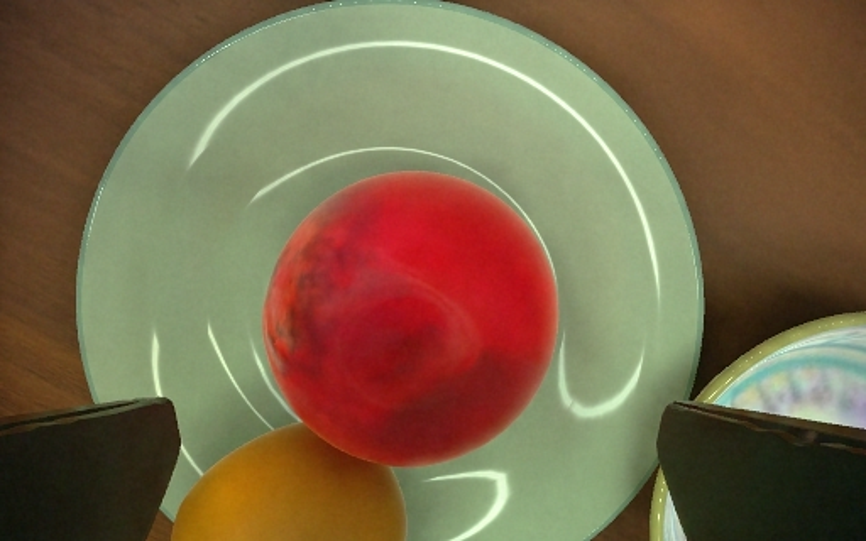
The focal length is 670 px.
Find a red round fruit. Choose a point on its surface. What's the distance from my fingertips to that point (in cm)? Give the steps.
Where the fingertips would meet: pixel (415, 387), depth ~ 11.3 cm
Red round fruit: pixel (457, 308), depth ~ 14.4 cm
Forward = object depth - fingertip depth = 14.4 - 11.3 = 3.1 cm
Right of the fingertips ~ 0.8 cm
Down from the fingertips ~ -1.1 cm
Distance = sqrt(forward**2 + right**2 + down**2) = sqrt(3.1**2 + 0.8**2 + (-1.1)**2) = 3.4 cm
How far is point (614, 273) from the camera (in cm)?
20.4
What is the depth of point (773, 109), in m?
0.213
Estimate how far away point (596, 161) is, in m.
0.195
